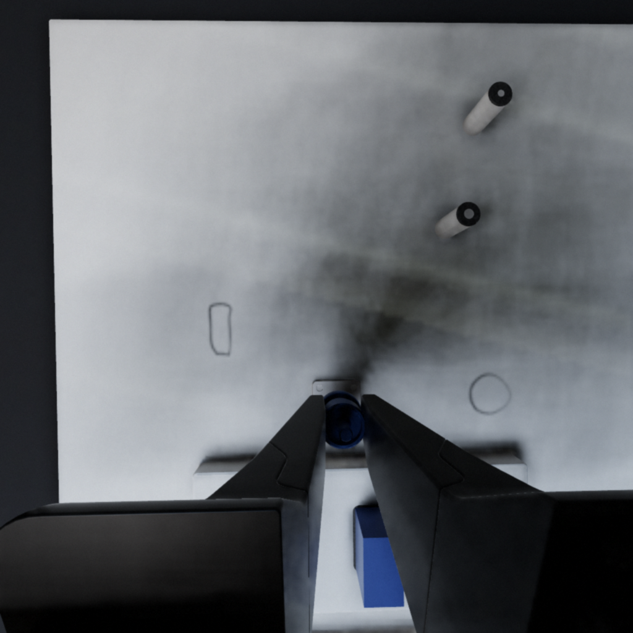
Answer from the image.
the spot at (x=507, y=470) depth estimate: 12.0 centimetres
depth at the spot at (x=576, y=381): 12.9 centimetres
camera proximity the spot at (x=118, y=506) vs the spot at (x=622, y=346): The spot at (x=118, y=506)
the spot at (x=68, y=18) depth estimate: 12.9 centimetres
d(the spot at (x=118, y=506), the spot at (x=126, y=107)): 14.0 centimetres
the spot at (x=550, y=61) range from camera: 12.8 centimetres
